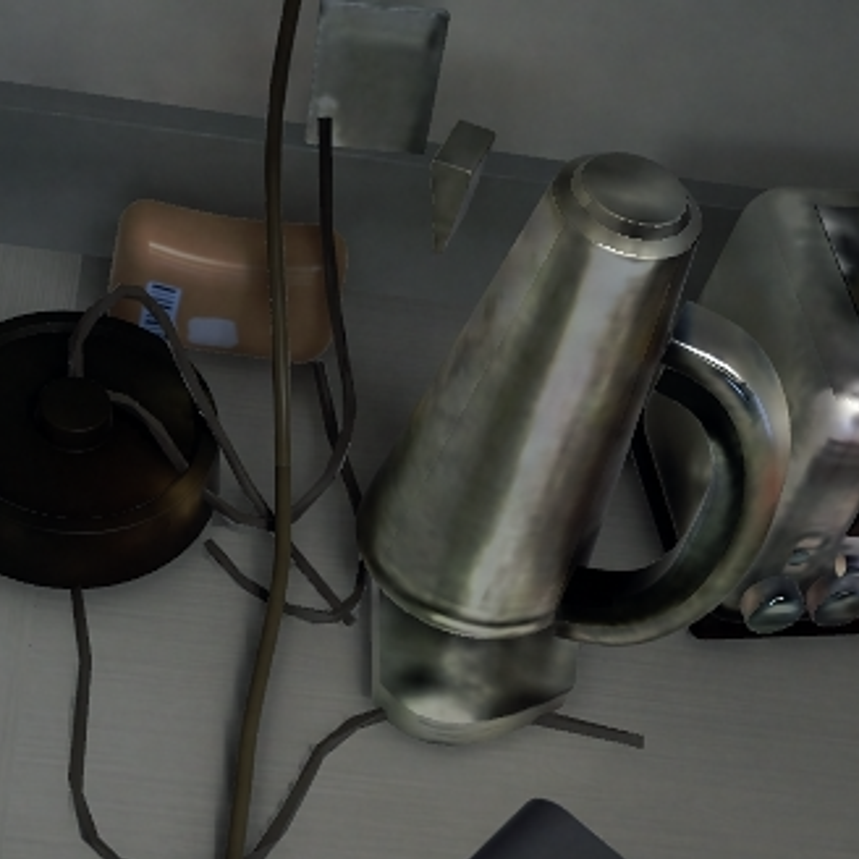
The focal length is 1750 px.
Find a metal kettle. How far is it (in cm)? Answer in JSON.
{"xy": [614, 237], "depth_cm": 67.7}
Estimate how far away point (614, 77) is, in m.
0.91
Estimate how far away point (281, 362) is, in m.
0.87
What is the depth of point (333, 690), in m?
0.84
